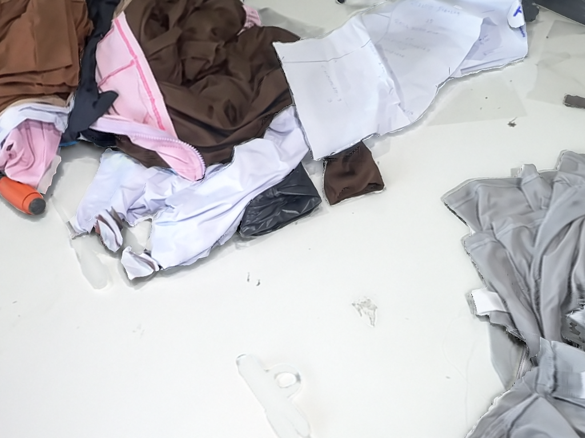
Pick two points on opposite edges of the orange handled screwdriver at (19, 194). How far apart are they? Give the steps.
Real size ≈ 3.2 cm
Edge pixels: (14, 206), (25, 184)
Apparent size = sqrt((25 - 14)^2 + (206 - 184)^2) = 25 px
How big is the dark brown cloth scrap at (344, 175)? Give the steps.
Real size ≈ 7.7 cm
Edge pixels: (321, 186), (375, 162)
Apparent size = sqrt((375 - 321)^2 + (186 - 162)^2) = 59 px
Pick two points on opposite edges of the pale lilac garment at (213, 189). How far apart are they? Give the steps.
Real size ≈ 29.5 cm
Edge pixels: (66, 228), (294, 168)
Apparent size = sqrt((294 - 66)^2 + (228 - 168)^2) = 236 px
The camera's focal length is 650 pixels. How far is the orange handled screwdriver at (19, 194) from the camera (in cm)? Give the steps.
Distance = focal length * real size / apparent size = 650 * 3.2 / 25 = 83.2 cm
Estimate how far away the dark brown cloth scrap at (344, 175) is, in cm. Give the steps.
Distance = focal length * real size / apparent size = 650 * 7.7 / 59 = 84.8 cm
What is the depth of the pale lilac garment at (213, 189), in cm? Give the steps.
Distance = focal length * real size / apparent size = 650 * 29.5 / 236 = 81.2 cm
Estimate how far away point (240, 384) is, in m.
0.667
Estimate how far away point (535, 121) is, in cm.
89.1
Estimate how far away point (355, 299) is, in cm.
72.4
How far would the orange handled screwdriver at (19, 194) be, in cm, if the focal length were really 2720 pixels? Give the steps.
Distance = focal length * real size / apparent size = 2720 * 3.2 / 25 = 348.2 cm
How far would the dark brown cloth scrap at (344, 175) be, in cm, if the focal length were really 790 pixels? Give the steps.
Distance = focal length * real size / apparent size = 790 * 7.7 / 59 = 103.1 cm
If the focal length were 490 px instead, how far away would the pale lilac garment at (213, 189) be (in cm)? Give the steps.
Distance = focal length * real size / apparent size = 490 * 29.5 / 236 = 61.2 cm
